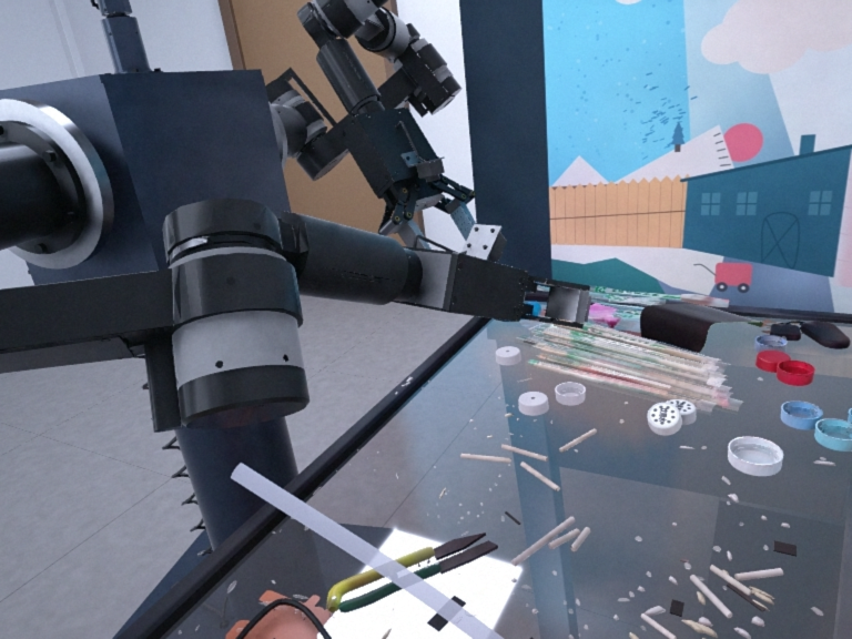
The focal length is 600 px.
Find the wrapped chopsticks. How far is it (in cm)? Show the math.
Pixel: (609, 347)
Edges: (532, 329), (717, 377)
Apparent span = √((717 − 532)² + (377 − 329)²) = 191 px
Physical span ≈ 22.4 cm
Distance from the camera = focal length × physical span ÷ apparent span = 600 × 22.4 ÷ 191 = 70.4 cm
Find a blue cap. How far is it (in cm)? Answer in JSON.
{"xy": [809, 411], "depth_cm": 54.2}
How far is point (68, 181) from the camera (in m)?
0.563
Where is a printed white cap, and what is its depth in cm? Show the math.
Pixel: (667, 419)
Edges: (664, 402), (664, 435)
Apparent span = 435 − 402 = 33 px
Physical span ≈ 3.0 cm
Distance from the camera = focal length × physical span ÷ apparent span = 600 × 3.0 ÷ 33 = 54.5 cm
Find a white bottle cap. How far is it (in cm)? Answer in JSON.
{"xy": [571, 391], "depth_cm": 62.9}
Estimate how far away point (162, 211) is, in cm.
64.2
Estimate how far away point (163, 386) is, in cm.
27.6
